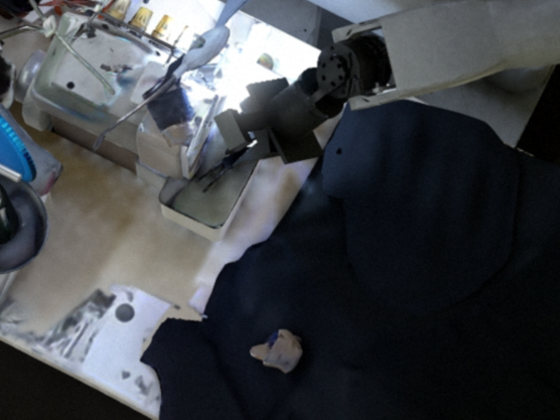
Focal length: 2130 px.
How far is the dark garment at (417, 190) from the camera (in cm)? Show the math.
Physical size: about 25.8 cm
Endpoints: (405, 309), (427, 104)
Size in pixels = sqrt((427 - 405)^2 + (309 - 104)^2) = 206 px
Depth = focal length * physical size / size in pixels = 2130 * 25.8 / 206 = 266.8 cm
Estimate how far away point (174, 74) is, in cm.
239.1
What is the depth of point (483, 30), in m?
2.299
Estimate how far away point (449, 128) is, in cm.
259.4
